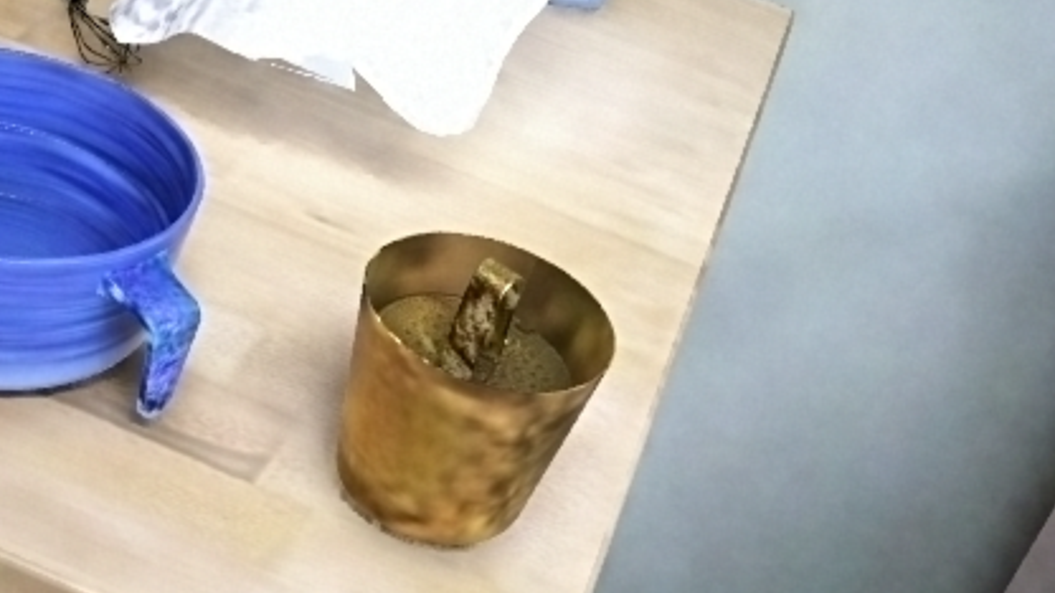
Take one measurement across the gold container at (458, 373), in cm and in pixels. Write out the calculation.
Real size ~ 8.6 cm
Endpoints: (383, 524), (521, 248)
Apparent size = sqrt((521 - 383)**2 + (524 - 248)**2) = 309 px
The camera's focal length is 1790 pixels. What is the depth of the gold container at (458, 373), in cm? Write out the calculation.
Depth = focal length * real size / apparent size = 1790 * 8.6 / 309 = 49.8 cm
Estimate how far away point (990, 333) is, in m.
0.955
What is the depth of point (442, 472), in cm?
46.0
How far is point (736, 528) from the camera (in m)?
1.054
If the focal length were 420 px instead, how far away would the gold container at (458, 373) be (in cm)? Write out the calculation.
Depth = focal length * real size / apparent size = 420 * 8.6 / 309 = 11.7 cm
